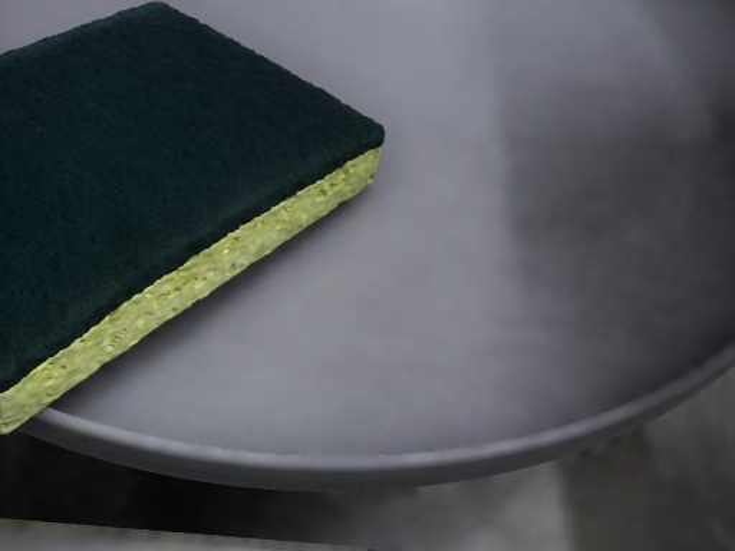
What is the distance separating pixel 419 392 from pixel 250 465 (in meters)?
0.042

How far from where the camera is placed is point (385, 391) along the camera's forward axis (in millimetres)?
213

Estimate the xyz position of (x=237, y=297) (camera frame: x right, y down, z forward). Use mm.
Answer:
(-27, 5, 228)

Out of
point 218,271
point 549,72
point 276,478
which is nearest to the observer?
point 276,478

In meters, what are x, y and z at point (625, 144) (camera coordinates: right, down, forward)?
(0.065, -0.033, 0.275)

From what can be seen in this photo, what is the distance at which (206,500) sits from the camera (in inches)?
11.24

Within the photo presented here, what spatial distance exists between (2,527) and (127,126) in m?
0.103

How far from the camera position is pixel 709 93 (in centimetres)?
29.1

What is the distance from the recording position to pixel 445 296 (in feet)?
0.769

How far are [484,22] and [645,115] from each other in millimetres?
54

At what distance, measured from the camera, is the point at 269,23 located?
296 millimetres

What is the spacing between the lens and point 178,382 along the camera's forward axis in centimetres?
20.9

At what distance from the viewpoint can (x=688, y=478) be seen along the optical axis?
1.017 feet

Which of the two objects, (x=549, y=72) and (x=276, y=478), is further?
(x=549, y=72)

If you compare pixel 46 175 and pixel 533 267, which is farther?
pixel 533 267

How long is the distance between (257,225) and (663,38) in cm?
14.8

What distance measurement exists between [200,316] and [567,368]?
75mm

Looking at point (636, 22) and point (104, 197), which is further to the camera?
point (636, 22)

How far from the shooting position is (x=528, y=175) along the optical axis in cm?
26.4

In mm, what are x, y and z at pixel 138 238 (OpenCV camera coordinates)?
(-42, -7, 199)

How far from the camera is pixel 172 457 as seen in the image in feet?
0.612

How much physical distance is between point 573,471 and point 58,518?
0.456ft

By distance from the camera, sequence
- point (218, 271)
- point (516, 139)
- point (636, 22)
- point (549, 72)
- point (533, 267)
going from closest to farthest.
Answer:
1. point (218, 271)
2. point (533, 267)
3. point (516, 139)
4. point (549, 72)
5. point (636, 22)
